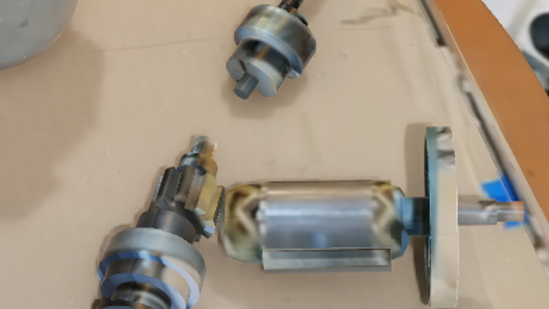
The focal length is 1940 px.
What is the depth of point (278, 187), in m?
0.879
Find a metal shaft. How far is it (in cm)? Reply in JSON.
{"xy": [281, 56], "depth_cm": 94.0}
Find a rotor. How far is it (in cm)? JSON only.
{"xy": [271, 221], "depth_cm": 86.8}
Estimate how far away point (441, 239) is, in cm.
84.1
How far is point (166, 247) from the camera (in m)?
0.838
